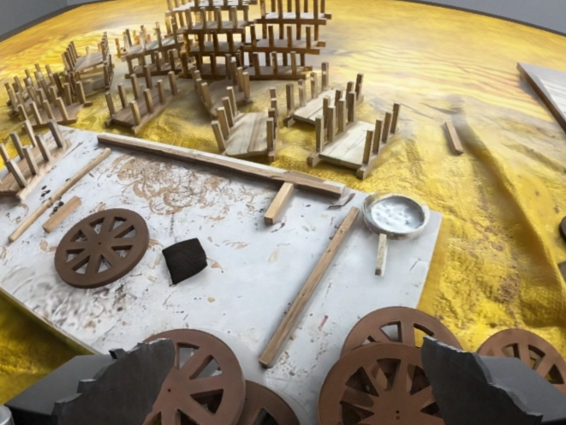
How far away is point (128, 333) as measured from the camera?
1.229 feet

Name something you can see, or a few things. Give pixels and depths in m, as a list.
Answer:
- dark brown curved block (178,265): 0.430 m

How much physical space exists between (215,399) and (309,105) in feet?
1.82

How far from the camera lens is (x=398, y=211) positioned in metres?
0.48

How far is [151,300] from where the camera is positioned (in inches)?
15.97

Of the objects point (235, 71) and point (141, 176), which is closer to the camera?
point (141, 176)

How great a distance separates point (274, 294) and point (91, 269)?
0.719 ft

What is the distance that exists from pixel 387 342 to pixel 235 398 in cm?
13.3

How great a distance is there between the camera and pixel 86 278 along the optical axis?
0.42 metres

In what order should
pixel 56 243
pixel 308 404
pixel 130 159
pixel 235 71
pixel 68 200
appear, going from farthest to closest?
pixel 235 71 > pixel 130 159 > pixel 68 200 > pixel 56 243 > pixel 308 404

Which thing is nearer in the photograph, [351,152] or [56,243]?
[56,243]

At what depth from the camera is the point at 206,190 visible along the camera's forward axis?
542 mm

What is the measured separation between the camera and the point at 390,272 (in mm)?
416

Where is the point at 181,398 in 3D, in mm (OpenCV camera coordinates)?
(-87, 153, 306)

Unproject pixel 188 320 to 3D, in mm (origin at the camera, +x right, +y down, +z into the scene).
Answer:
(-94, 106, 384)

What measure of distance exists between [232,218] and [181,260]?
0.302 feet

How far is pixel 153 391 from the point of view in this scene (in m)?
0.09

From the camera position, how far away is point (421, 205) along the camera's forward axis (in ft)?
1.55
